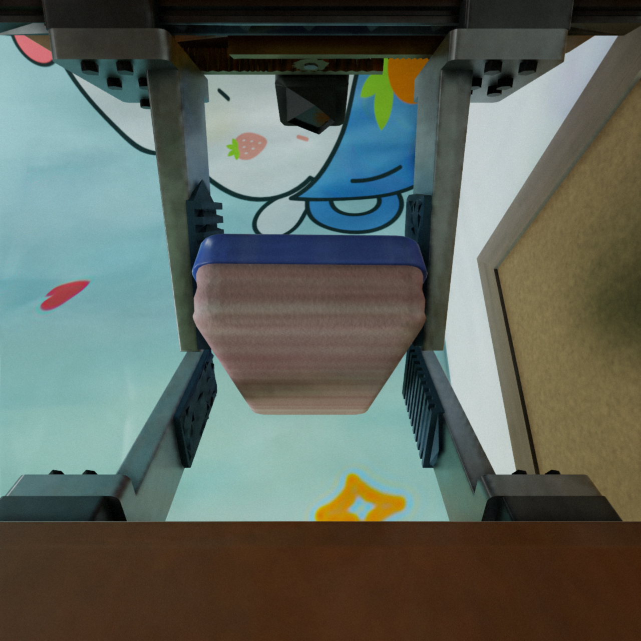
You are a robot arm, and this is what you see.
Operator: How far do you reckon the eraser at 314,324 is from pixel 615,195? Roughly is fine.
Robot: approximately 16 cm
Operator: What depth does the camera see pixel 348,151 at? Roughly is fine.
Robot: approximately 57 cm
Operator: What's the distance to pixel 567,191 from the camera position? Roughly is fine.
Robot: approximately 21 cm
Operator: How far does pixel 567,191 sit from pixel 348,151? Roughly is fine.
Robot: approximately 40 cm
Operator: Which is nearest the camera out of pixel 615,195 and pixel 330,346?
Robot: pixel 330,346
Operator: Which is closer to where the photo was taken from, pixel 139,421 or the eraser at 314,324?
Robot: the eraser at 314,324
